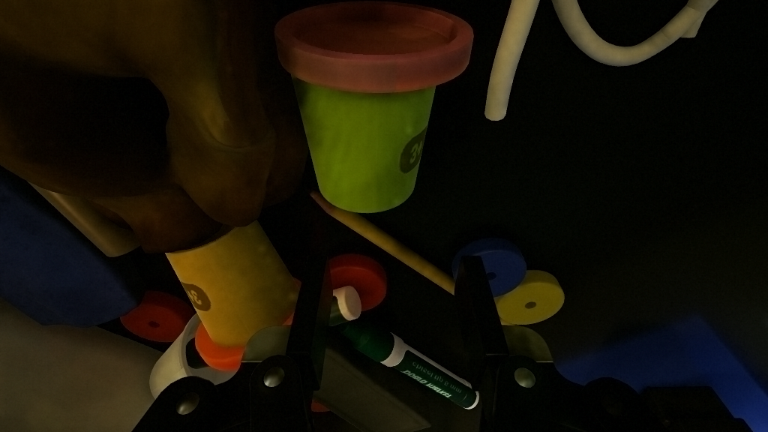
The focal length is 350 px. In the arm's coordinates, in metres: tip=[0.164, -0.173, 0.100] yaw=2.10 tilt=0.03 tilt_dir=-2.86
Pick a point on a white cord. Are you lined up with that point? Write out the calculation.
White cord: at (567, 17)
Where the gripper would land: (391, 200)
Gap right in the image ≈ 0.056 m
Gap up in the image ≈ 0.075 m
Image right, in the arm's axes = (cos(yaw), sin(yaw)) = (cos(2.10), sin(2.10)) = (-0.505, 0.863)
Image up, in the arm's axes = (-sin(yaw), cos(yaw)) = (-0.863, -0.505)
Move = gap right · image right + gap up · image up = 0.056 · (-0.505, 0.863) + 0.075 · (-0.863, -0.505) = (-0.093, 0.010) m
New position = tip + move = (0.164, -0.173) + (-0.093, 0.010) = (0.071, -0.163) m
Length of the move = √((-0.093)² + 0.010²) = 0.094 m
Lined up (within 0.02 m)? 0.094 ≥ 0.02, so no
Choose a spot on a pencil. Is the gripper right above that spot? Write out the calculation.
Pencil: at (440, 277)
Where the gripper would land: (391, 200)
Gap right in the image ≈ 0.027 m
Gap up in the image ≈ -0.046 m
Image right, in the arm's axes = (cos(yaw), sin(yaw)) = (cos(2.10), sin(2.10)) = (-0.505, 0.863)
Image up, in the arm's axes = (-sin(yaw), cos(yaw)) = (-0.863, -0.505)
Move = gap right · image right + gap up · image up = 0.027 · (-0.505, 0.863) + (-0.046) · (-0.863, -0.505) = (0.026, 0.047) m
New position = tip + move = (0.164, -0.173) + (0.026, 0.047) = (0.190, -0.126) m
Length of the move = √(0.026² + 0.047²) = 0.054 m
Lined up (within 0.02 m)? 0.054 ≥ 0.02, so no
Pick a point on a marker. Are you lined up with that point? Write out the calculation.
Marker: at (438, 379)
Where the gripper would land: (391, 200)
Gap right in the image ≈ 0.033 m
Gap up in the image ≈ -0.136 m
Image right, in the arm's axes = (cos(yaw), sin(yaw)) = (cos(2.10), sin(2.10)) = (-0.505, 0.863)
Image up, in the arm's axes = (-sin(yaw), cos(yaw)) = (-0.863, -0.505)
Move = gap right · image right + gap up · image up = 0.033 · (-0.505, 0.863) + (-0.136) · (-0.863, -0.505) = (0.101, 0.097) m
New position = tip + move = (0.164, -0.173) + (0.101, 0.097) = (0.265, -0.076) m
Length of the move = √(0.101² + 0.097²) = 0.140 m
Lined up (within 0.02 m)? 0.140 ≥ 0.02, so no
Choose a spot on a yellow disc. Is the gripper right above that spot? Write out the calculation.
Yellow disc: at (538, 298)
Where the gripper would land: (391, 200)
Gap right in the image ≈ 0.080 m
Gap up in the image ≈ -0.058 m
Image right, in the arm's axes = (cos(yaw), sin(yaw)) = (cos(2.10), sin(2.10)) = (-0.505, 0.863)
Image up, in the arm's axes = (-sin(yaw), cos(yaw)) = (-0.863, -0.505)
Move = gap right · image right + gap up · image up = 0.080 · (-0.505, 0.863) + (-0.058) · (-0.863, -0.505) = (0.010, 0.098) m
New position = tip + move = (0.164, -0.173) + (0.010, 0.098) = (0.174, -0.075) m
Length of the move = √(0.010² + 0.098²) = 0.099 m
Lined up (within 0.02 m)? 0.099 ≥ 0.02, so no
